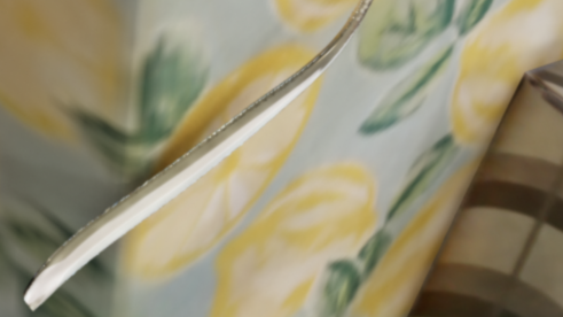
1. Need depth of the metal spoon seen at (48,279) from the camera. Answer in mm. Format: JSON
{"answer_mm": 949}
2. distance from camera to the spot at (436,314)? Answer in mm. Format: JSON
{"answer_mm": 1153}
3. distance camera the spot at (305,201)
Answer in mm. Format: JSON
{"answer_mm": 1044}
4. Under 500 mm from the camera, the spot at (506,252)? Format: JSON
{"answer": false}
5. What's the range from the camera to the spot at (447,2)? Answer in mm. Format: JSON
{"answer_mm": 1039}
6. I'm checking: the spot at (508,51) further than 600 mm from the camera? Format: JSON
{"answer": true}
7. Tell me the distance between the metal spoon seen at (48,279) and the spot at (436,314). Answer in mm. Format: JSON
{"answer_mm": 234}
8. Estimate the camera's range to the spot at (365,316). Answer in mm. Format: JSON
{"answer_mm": 1134}
